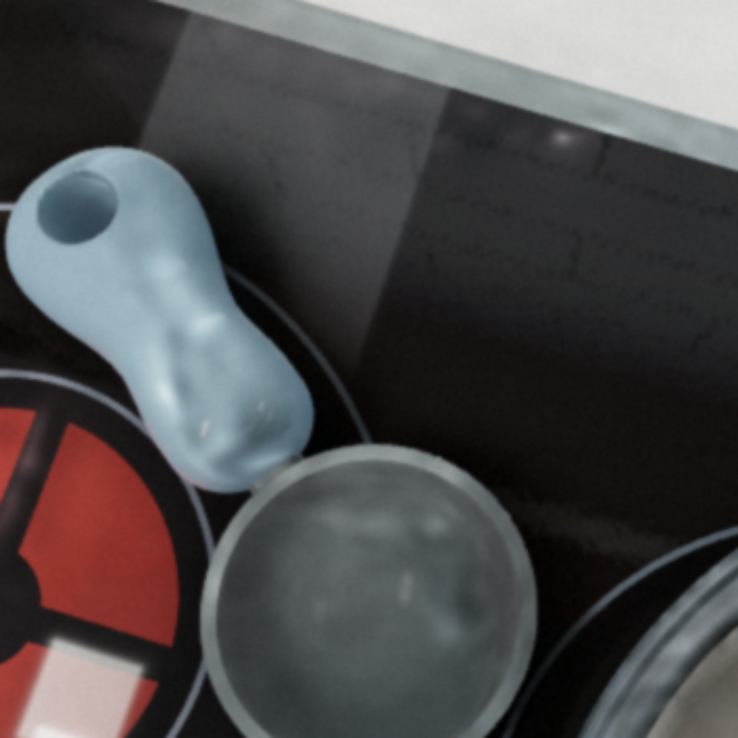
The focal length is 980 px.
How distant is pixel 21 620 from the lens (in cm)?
12.8

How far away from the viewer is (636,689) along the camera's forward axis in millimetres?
88

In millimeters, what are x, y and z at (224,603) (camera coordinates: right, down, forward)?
(-16, 26, 110)

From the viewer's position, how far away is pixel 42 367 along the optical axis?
0.135m

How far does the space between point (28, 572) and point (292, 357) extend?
4.3 centimetres

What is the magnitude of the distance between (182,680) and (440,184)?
73 mm

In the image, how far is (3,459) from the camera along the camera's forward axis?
0.436 feet

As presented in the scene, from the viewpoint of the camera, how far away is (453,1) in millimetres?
146

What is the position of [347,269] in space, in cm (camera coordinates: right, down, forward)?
(-0.2, -1.3, 13.4)

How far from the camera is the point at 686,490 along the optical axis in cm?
12.1

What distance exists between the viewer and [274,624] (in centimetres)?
11.7

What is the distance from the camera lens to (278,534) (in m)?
0.117

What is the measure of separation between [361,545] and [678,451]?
0.042 m

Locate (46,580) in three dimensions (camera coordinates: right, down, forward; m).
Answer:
(-0.040, 0.027, 0.128)

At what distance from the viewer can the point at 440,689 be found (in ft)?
0.371

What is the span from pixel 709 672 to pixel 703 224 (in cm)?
5.9
